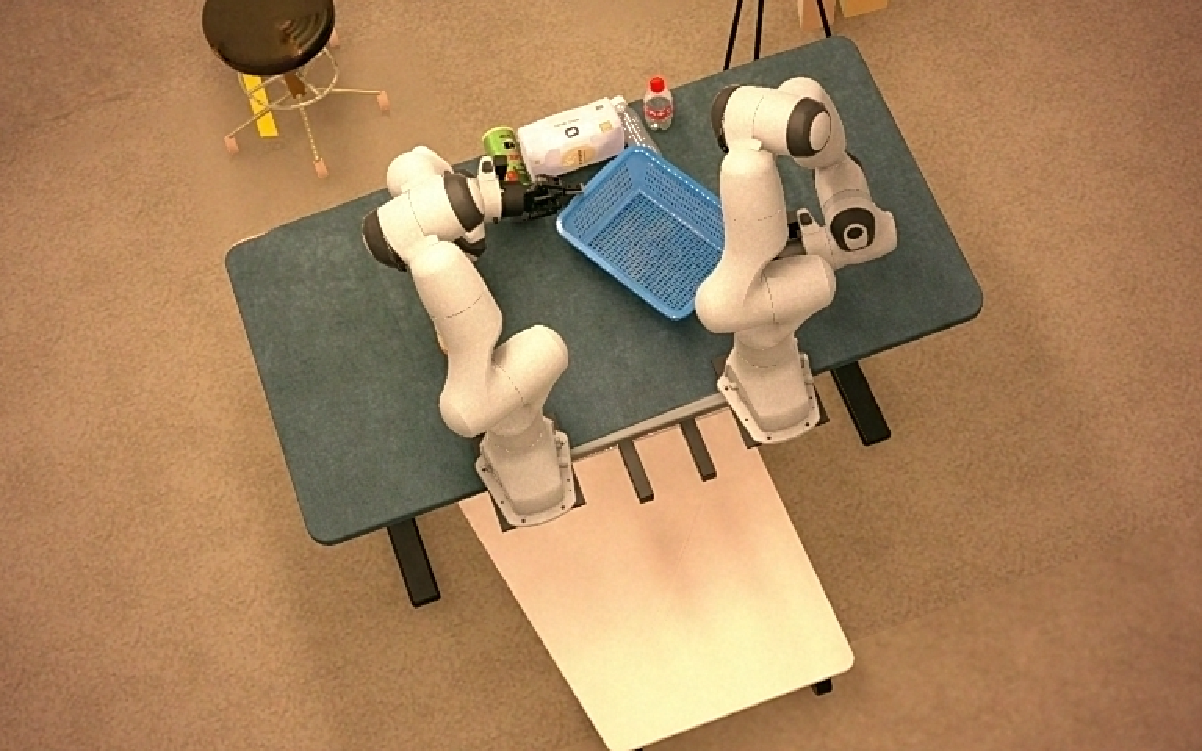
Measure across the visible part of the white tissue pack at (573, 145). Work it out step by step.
Physical span ≈ 12.4 cm
Opposite edges: (562, 113), (581, 167)
Apparent span = √((581 - 562)² + (167 - 113)²) = 57 px
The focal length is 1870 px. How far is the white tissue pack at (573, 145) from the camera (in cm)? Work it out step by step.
Depth = focal length · physical span / apparent span = 1870 · 12.4 / 57 = 406.8 cm
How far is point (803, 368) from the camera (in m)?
3.683
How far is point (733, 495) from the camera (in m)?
4.194
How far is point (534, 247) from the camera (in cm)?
385.3
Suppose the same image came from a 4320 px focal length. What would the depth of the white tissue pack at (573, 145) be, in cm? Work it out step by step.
Depth = focal length · physical span / apparent span = 4320 · 12.4 / 57 = 939.8 cm
